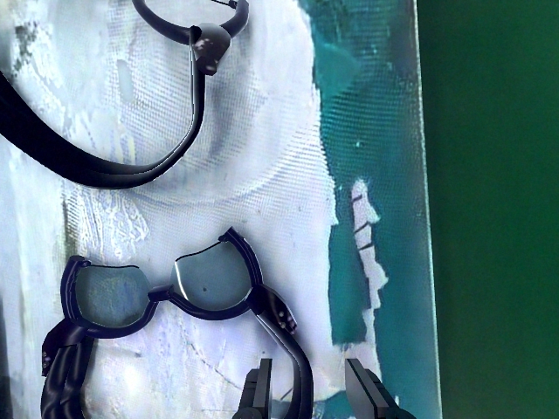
quick q: point (140, 393) under 10 in from the cam?
[A] Yes
[B] No

[A]

From where this photo was taken, how far away is point (289, 78)?
[A] 23.9 in
[B] 11.0 in
[C] 5.1 in
[D] 2.3 in

[C]

Please tell me the depth of point (473, 71) as seen from the camera.
[A] 15.2 in
[B] 8.7 in
[C] 5.0 in
[D] 26.6 in

[C]

